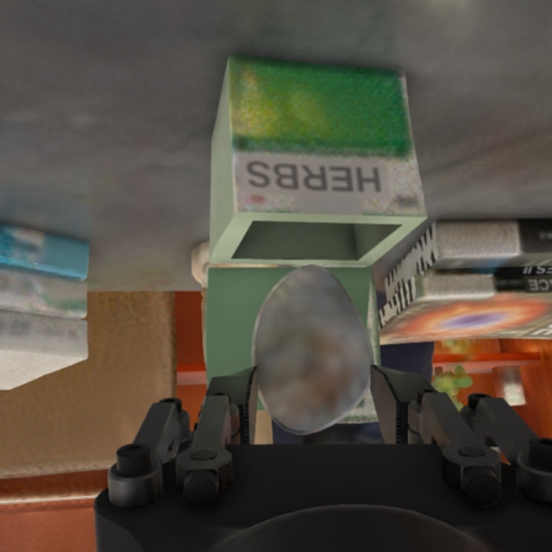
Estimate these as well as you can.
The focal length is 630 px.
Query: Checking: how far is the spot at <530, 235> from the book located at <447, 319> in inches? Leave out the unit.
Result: 4.7
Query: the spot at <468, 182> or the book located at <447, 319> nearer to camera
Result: spot at <468, 182>
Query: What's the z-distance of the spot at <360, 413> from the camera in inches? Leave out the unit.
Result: 18.5
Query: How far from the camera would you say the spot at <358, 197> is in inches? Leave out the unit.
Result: 10.2
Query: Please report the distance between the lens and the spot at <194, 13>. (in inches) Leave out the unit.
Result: 9.7
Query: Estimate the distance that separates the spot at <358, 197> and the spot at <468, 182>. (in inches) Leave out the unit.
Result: 6.7
